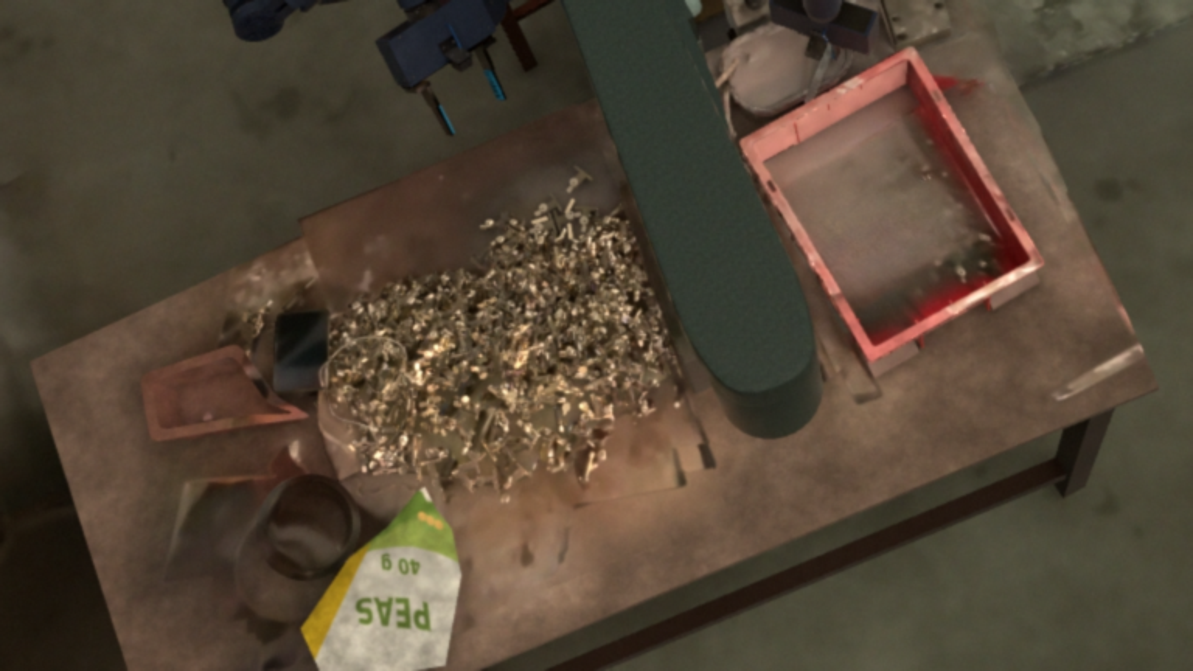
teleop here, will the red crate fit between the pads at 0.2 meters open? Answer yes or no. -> no
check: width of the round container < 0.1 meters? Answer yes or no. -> no
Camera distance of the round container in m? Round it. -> 3.2
